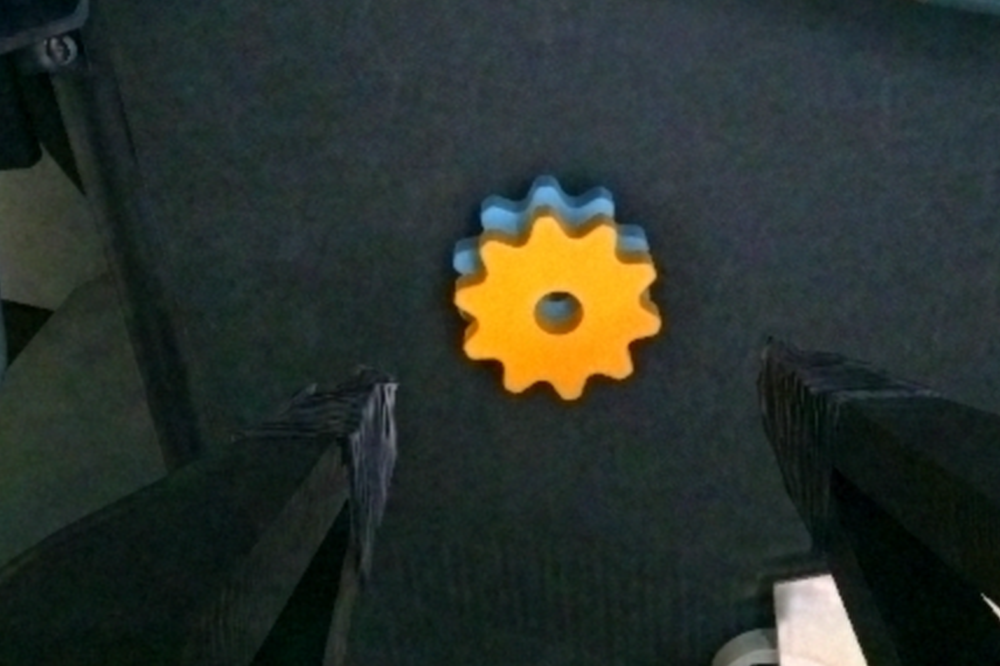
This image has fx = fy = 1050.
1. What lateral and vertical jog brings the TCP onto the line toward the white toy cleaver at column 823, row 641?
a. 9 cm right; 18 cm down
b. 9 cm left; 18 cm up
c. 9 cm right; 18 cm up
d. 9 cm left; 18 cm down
a
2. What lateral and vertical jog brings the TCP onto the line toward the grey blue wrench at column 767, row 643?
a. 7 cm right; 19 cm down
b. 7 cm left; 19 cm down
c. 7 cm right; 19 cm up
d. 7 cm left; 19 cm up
a
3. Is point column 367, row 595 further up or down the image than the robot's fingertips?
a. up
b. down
b
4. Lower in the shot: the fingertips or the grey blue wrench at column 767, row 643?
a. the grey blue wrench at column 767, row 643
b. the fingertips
a
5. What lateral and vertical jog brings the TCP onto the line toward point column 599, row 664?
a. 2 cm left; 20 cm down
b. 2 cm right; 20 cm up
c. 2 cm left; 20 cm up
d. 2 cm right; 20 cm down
d
